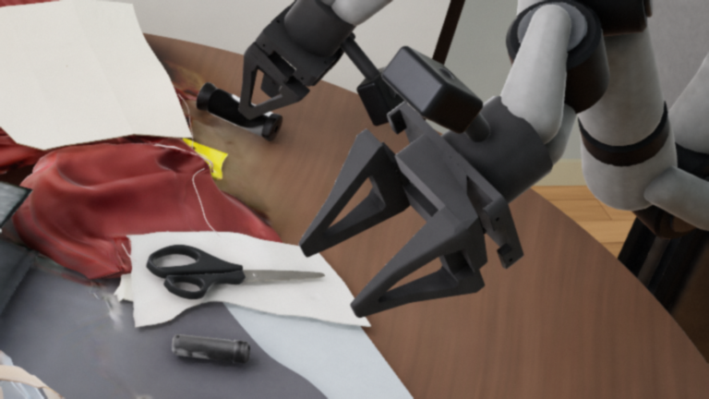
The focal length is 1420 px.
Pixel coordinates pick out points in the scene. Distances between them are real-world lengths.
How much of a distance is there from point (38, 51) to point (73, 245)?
0.219 m

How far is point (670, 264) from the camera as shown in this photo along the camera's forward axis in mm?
1487

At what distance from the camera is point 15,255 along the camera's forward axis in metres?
1.140

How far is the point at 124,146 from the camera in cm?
122.0

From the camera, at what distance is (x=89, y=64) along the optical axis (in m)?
1.274

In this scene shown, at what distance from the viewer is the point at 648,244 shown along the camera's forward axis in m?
1.539

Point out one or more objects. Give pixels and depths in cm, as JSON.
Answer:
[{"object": "black handled scissors", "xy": [221, 272], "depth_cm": 116.5}, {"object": "black white cylinder", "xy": [267, 127], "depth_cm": 135.6}]

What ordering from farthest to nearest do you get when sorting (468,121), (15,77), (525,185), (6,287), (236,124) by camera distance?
(236,124) > (15,77) > (6,287) > (525,185) > (468,121)

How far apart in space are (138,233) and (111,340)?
0.121m

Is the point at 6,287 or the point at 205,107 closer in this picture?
the point at 6,287

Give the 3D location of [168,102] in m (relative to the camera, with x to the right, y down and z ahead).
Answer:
(-0.166, -0.086, 1.267)

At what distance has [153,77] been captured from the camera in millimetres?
1287

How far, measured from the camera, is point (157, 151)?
1.233 meters

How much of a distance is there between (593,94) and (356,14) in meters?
0.429

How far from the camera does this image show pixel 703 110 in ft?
3.563

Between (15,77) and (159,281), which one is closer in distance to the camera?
(159,281)

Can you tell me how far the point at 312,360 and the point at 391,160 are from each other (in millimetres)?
331

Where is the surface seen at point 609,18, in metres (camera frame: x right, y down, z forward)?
(0.158, -0.111, 0.874)
